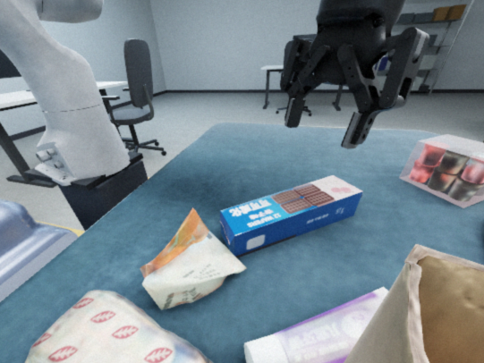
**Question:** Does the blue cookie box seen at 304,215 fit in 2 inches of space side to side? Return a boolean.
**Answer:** False

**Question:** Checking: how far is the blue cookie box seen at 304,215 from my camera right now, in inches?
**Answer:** 10.8 inches.

